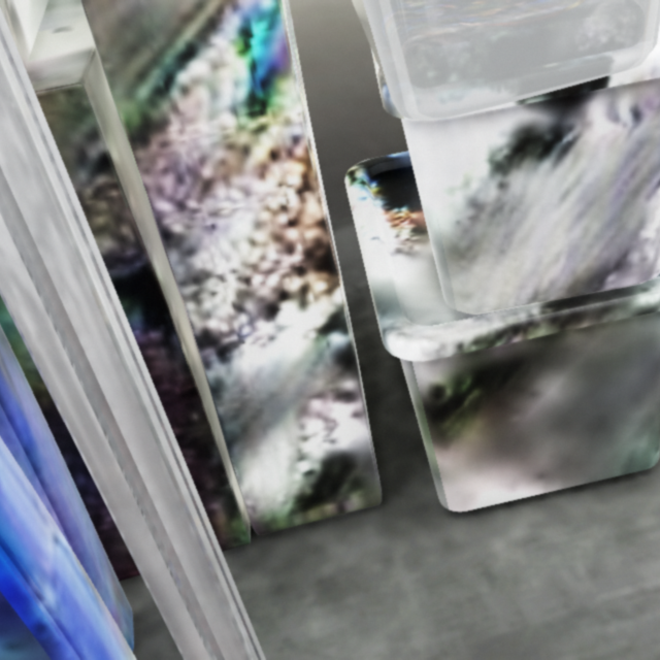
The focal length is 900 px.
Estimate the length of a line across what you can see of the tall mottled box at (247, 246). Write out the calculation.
True span: about 15.0 cm
Endpoints: (172, 271), (329, 220)
Span in the image = sqrt((329 - 172)^2 + (271 - 220)^2) = 165 px
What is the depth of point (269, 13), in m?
0.70
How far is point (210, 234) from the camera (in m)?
0.80
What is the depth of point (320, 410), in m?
0.95
